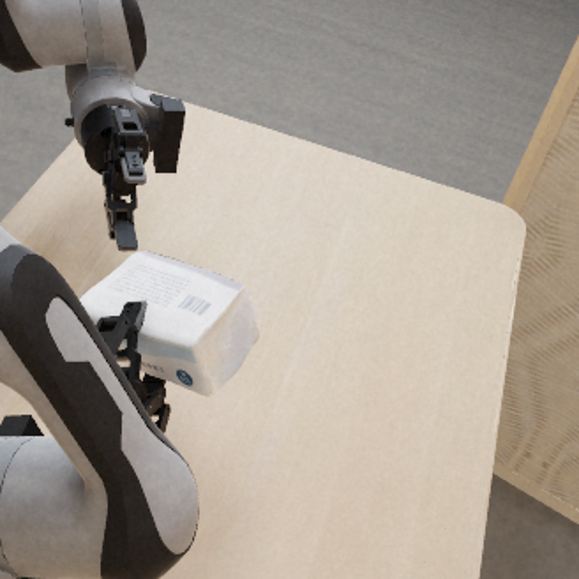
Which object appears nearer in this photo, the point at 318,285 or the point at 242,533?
the point at 242,533

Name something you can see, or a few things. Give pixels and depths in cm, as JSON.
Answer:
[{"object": "white tissue packet", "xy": [219, 330], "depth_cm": 85.4}]

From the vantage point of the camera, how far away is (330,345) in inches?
46.96

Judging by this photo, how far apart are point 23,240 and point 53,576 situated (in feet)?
2.214

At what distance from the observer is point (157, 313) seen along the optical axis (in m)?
0.864

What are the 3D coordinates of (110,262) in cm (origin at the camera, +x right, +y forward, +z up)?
(-23.3, 122.0, 3.6)

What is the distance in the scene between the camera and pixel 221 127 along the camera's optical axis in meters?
1.502

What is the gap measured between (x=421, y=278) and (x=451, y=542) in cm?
43.4

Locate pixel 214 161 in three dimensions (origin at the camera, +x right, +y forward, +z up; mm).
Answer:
(-114, 1431, 195)

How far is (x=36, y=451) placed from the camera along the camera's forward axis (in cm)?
62.7

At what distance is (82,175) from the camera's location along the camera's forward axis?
133.9 cm

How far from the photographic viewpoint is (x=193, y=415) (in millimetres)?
1063

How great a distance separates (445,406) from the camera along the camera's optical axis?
115.5 cm

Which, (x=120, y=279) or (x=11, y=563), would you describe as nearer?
(x=11, y=563)

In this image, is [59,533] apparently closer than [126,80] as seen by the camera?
Yes

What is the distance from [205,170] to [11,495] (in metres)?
0.864

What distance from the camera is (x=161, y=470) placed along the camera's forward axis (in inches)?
23.73

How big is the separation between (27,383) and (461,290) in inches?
35.24
